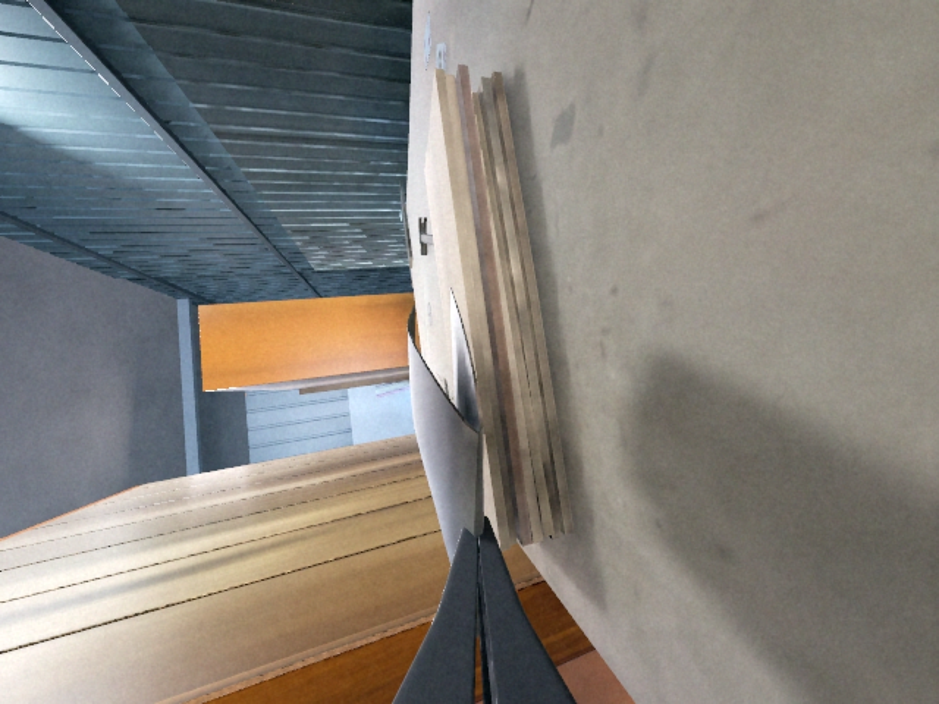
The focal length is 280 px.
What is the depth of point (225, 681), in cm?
28.0
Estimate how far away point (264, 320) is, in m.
1.59
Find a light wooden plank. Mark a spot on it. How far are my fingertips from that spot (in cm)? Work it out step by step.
Where the fingertips would meet: at (476, 526), depth ≈ 9.3 cm
Light wooden plank: at (546, 390), depth ≈ 27.6 cm
Forward = object depth − fingertip depth = 27.6 − 9.3 = 18.3 cm
Right of the fingertips ≈ 7.3 cm
Down from the fingertips ≈ -1.9 cm
Distance = √(forward² + right² + down²) = √(18.3² + 7.3² + (-1.9)²) = 19.8 cm
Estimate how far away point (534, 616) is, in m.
0.35
